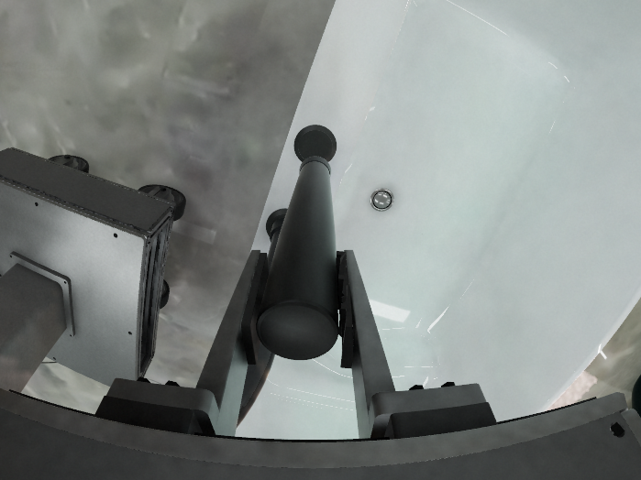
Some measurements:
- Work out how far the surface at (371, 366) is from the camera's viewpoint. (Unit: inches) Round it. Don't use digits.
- four inches
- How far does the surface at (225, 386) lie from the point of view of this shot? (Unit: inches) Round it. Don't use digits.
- three inches
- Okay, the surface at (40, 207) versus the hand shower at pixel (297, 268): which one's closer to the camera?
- the hand shower at pixel (297, 268)
